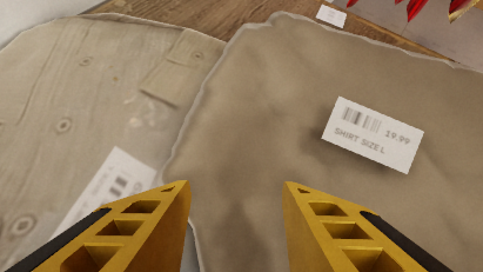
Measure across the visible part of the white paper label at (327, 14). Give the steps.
Physical span ≈ 3.8 cm
Edge pixels: (318, 10), (344, 21)
Apparent span = sqrt((344 - 318)^2 + (21 - 10)^2) = 28 px
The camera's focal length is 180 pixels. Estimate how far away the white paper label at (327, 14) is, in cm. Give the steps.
Depth = focal length * physical span / apparent span = 180 * 3.8 / 28 = 24.4 cm
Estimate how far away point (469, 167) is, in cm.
15.0
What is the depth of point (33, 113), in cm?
15.4
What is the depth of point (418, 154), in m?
0.152
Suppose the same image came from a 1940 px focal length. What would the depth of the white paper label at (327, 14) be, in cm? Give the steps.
Depth = focal length * physical span / apparent span = 1940 * 3.8 / 28 = 263.3 cm
